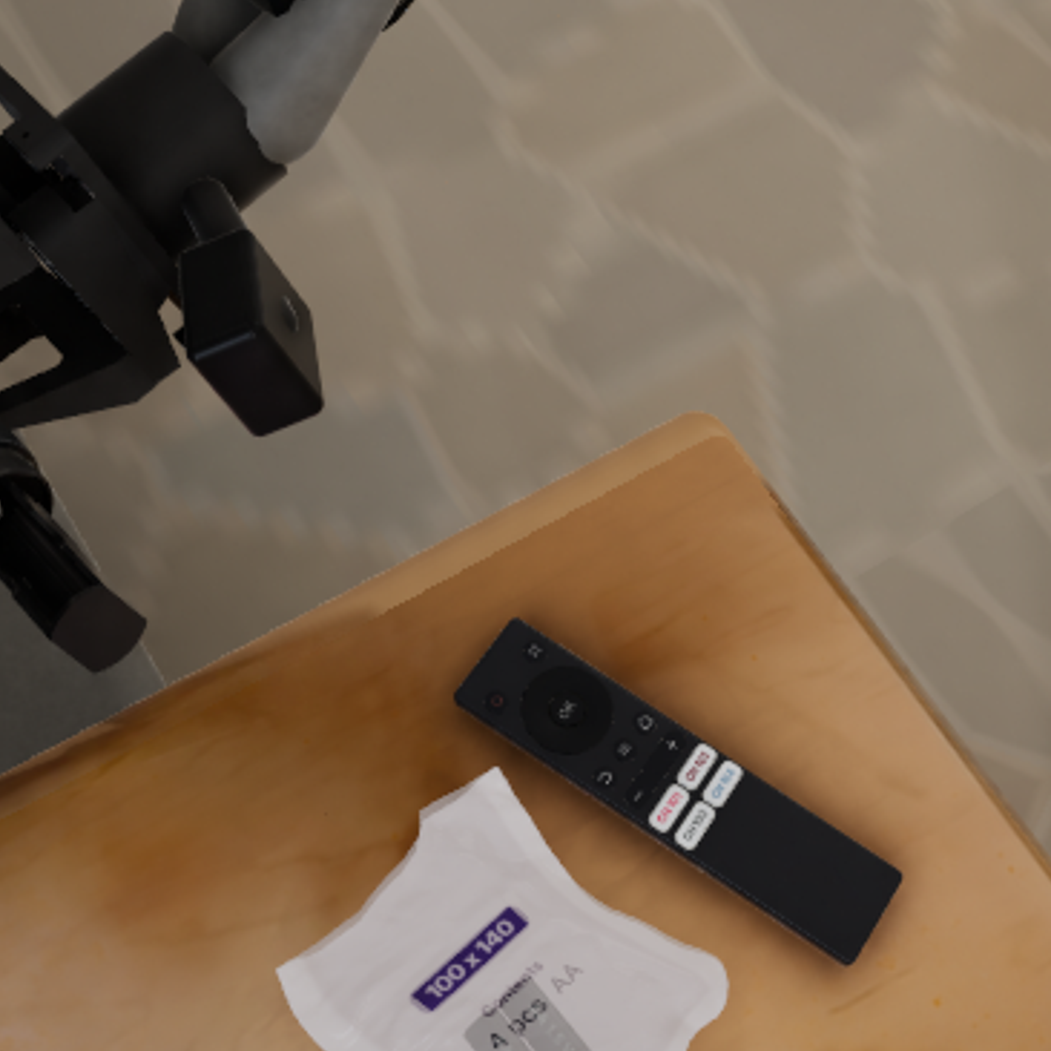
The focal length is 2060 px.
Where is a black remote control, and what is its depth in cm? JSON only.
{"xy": [613, 739], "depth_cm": 74.8}
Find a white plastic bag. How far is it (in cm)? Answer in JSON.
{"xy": [432, 980], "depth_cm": 69.0}
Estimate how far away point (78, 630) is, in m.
0.518
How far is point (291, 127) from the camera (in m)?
0.614
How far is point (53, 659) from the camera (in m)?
1.354
